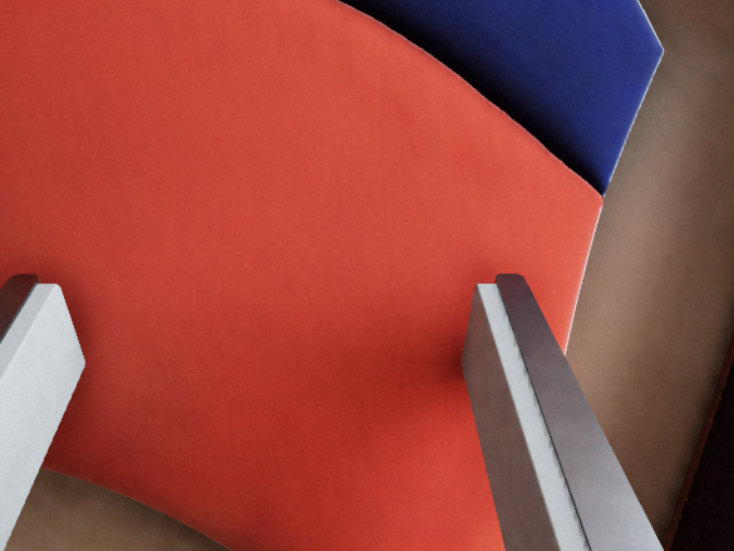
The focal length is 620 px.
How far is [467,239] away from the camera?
10.4cm

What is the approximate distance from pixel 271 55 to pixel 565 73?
4.9 cm

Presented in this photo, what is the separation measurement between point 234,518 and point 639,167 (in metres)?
0.105

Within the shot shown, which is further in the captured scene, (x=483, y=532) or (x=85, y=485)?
(x=85, y=485)

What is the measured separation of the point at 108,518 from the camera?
13.5 centimetres

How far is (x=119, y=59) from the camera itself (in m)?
0.095

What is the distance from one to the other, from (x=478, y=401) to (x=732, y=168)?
3.18 inches

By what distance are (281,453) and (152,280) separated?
0.120ft

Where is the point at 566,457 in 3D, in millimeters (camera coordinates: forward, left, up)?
(68, -22, -20)

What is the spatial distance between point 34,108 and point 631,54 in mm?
98

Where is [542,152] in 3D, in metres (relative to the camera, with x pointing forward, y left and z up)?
(0.108, -0.030, 0.021)

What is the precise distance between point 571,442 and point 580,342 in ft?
0.225

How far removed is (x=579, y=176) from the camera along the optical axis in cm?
11.2

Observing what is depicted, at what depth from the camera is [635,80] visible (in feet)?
0.352

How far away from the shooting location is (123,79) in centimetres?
9.6

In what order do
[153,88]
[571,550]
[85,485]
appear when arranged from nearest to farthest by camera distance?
[571,550] → [153,88] → [85,485]

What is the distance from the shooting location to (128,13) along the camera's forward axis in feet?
0.314

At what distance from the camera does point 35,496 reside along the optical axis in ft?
0.435

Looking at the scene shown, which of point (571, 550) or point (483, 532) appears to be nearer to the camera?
point (571, 550)

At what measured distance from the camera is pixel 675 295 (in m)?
0.134

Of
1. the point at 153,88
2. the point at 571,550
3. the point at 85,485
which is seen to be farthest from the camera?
the point at 85,485

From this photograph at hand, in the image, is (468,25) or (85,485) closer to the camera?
(468,25)

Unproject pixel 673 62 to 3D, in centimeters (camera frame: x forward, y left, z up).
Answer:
(12.7, -6.1, 4.3)
